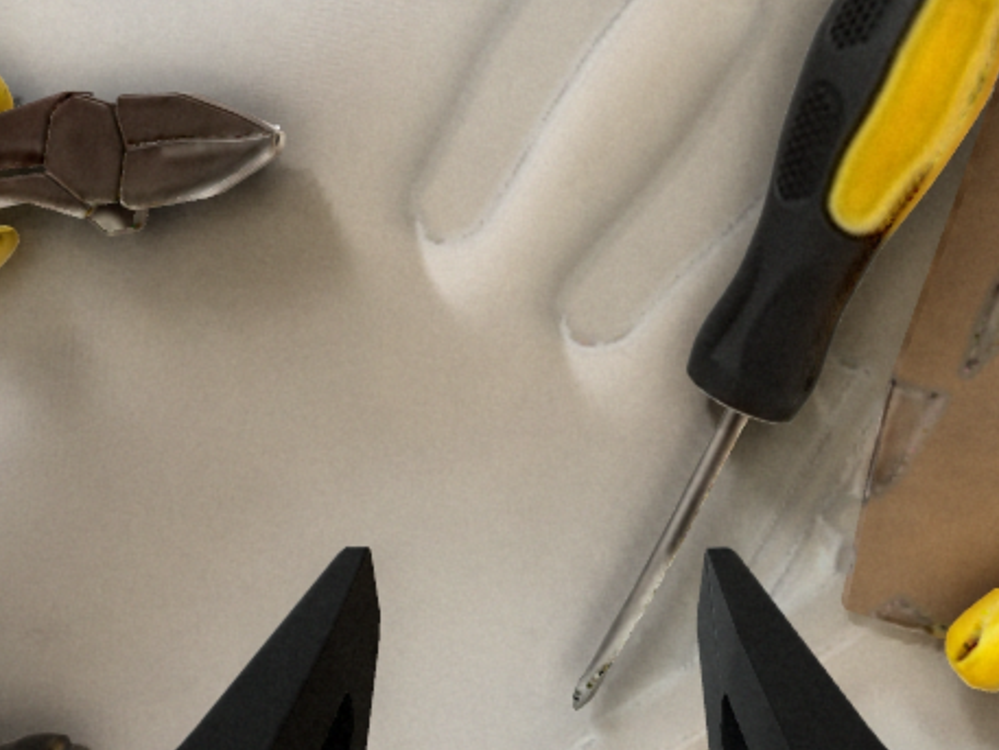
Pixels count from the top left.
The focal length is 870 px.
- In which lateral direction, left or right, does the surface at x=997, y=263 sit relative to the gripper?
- right
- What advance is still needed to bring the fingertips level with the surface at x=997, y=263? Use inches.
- 2.8 in
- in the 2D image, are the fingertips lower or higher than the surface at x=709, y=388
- lower
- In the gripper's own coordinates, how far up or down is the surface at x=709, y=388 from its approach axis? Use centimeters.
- down by 1.1 cm
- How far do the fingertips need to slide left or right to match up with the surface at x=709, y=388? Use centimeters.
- right by 2.9 cm
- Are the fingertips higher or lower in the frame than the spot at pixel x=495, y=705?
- higher
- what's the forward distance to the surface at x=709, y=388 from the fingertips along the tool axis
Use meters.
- 0.049 m
